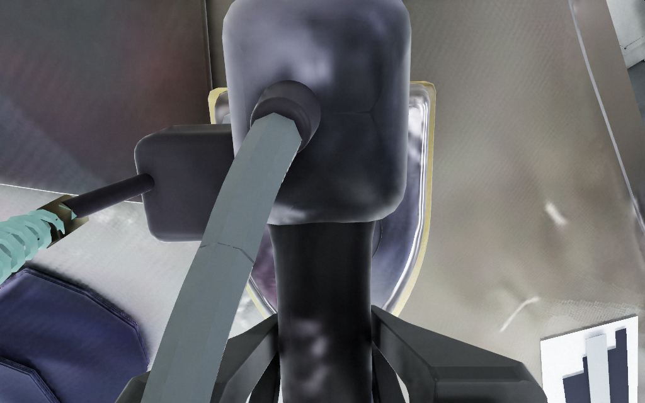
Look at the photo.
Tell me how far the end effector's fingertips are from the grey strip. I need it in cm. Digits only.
35.8
